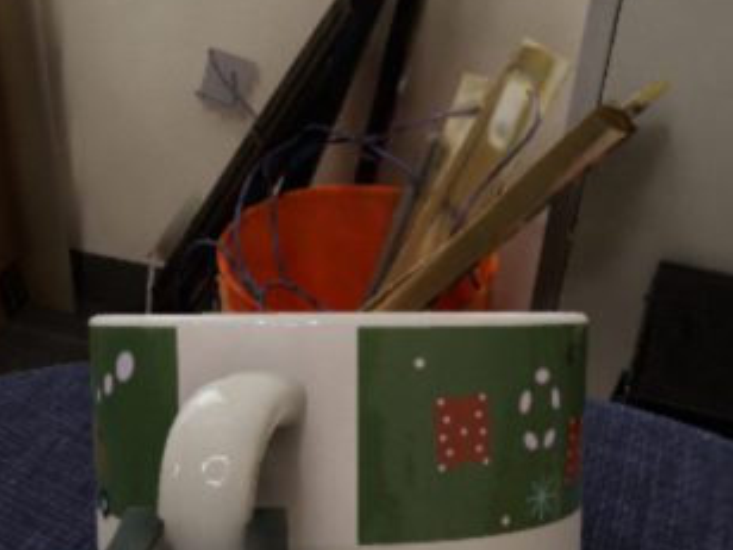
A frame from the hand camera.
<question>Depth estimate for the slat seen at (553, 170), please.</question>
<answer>~87.1 centimetres.</answer>
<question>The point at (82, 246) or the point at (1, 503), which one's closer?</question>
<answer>The point at (1, 503).</answer>
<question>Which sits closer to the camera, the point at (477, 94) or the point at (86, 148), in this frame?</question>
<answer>The point at (477, 94).</answer>
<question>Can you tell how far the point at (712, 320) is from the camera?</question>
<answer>~90.8 centimetres.</answer>
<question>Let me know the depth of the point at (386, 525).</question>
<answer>~19.6 centimetres.</answer>
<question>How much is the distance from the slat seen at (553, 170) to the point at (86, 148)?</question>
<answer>~86.0 centimetres.</answer>
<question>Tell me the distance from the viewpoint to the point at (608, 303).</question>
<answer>~104.1 centimetres.</answer>
